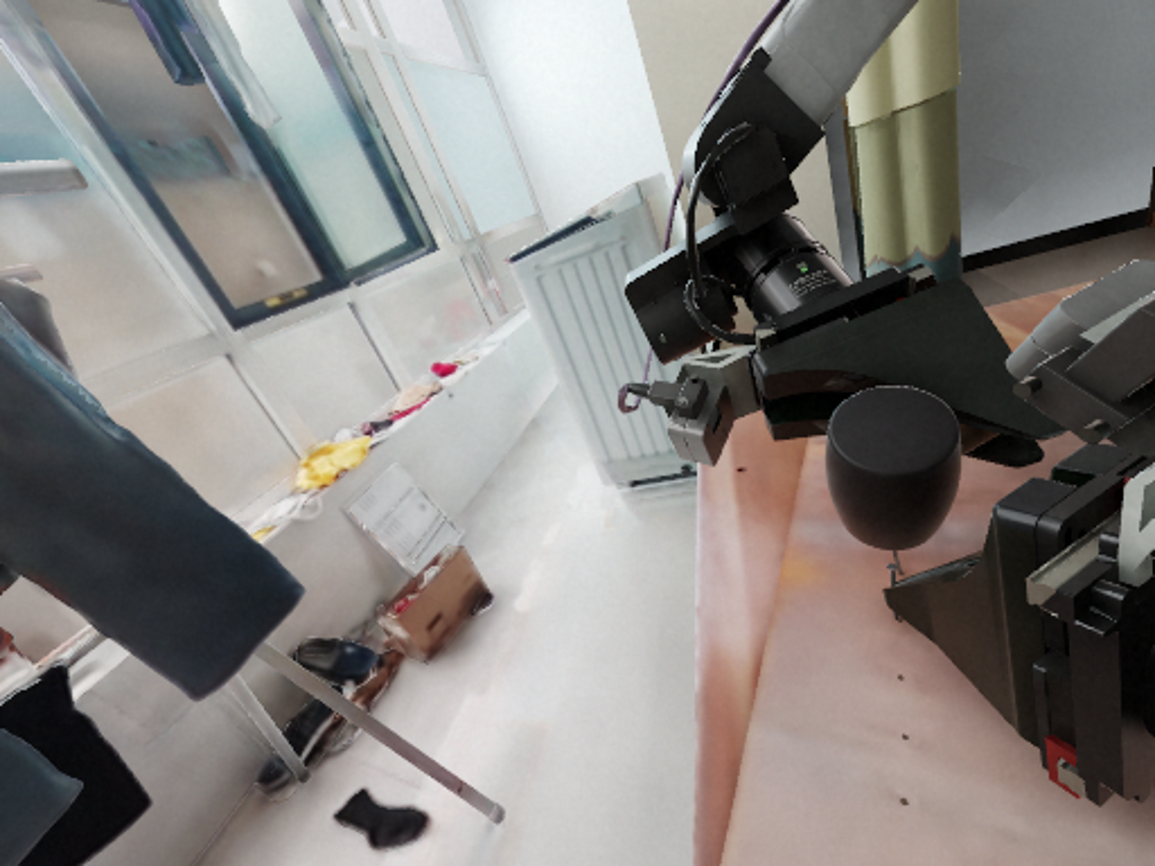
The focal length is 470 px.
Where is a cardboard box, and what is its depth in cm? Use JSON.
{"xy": [411, 614], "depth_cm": 135.6}
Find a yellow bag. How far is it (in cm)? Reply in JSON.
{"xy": [319, 458], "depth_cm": 171.3}
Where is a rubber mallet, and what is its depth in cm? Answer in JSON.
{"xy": [898, 481], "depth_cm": 19.1}
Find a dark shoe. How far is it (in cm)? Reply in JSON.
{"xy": [323, 657], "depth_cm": 134.5}
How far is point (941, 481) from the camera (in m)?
0.193
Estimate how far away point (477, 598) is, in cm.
152.9
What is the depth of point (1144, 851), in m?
0.154
